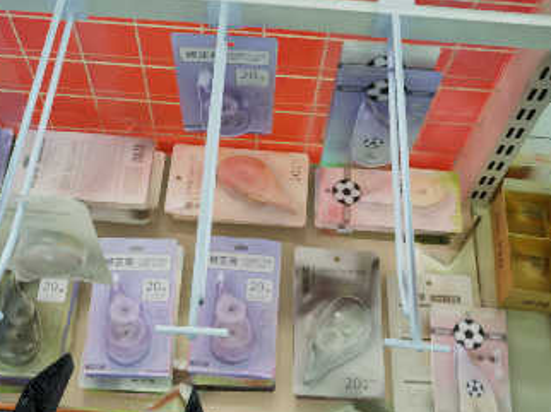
What's the as-the-crow-flies distance from the grey pack at (334, 325) to point (240, 170)? Use a full sentence.
distance from the grey pack at (334, 325) to point (240, 170) is roughly 208 mm
how far between point (21, 371) and point (105, 206)
Use a full sentence.
In the real scene, point (21, 371) and point (105, 206) are separated by 196 mm, point to point.
what's the real distance point (428, 359) to point (98, 147)
Use a full sentence.
distance from point (428, 359) to point (98, 147) is roughly 428 mm
What distance separates the grey pack at (334, 325) from the camera? Use a full sentence.
The grey pack at (334, 325) has a depth from the camera of 805 mm.
Looking at this photo, what's the depth of point (240, 170)? Use a full sentence.
Point (240, 170) appears at a camera distance of 885 mm.
Say the depth of point (21, 371). Use a full sentence.
The depth at point (21, 371) is 761 mm.
So how far away from us is point (98, 147) in this picture? Use a full sentence.
The estimated depth of point (98, 147) from the camera is 868 mm.
